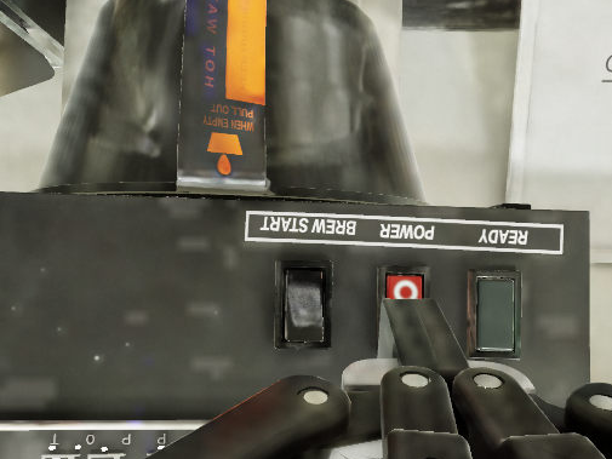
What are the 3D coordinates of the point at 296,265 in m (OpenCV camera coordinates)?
(-0.003, 0.010, 0.196)

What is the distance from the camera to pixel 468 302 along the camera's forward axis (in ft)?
0.663

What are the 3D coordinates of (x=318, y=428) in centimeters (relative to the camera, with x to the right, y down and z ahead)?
(0.2, 3.1, 11.2)

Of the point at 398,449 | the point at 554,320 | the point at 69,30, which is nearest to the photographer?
the point at 398,449

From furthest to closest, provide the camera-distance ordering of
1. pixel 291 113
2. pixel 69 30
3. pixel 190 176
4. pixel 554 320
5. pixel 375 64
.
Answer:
pixel 69 30, pixel 375 64, pixel 291 113, pixel 554 320, pixel 190 176

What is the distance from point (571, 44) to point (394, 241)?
0.548 m

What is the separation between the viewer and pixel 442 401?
0.118 metres

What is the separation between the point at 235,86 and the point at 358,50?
0.266 ft

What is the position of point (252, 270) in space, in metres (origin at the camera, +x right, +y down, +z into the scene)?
(-0.015, 0.012, 0.197)

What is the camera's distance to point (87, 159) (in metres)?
0.230

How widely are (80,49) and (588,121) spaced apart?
1.595ft

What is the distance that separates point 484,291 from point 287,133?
0.254ft

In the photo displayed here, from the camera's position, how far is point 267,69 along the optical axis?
230mm

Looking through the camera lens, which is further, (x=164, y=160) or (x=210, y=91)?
(x=164, y=160)

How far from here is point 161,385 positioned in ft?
0.629

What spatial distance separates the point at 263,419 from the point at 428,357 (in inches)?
1.63

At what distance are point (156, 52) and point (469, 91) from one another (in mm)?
558

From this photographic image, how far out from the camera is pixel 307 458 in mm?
116

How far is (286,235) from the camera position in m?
0.198

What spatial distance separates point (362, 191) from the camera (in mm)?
231

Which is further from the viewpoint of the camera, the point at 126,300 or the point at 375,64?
the point at 375,64

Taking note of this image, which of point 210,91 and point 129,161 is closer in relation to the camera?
point 210,91

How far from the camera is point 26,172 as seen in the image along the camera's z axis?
0.752 meters
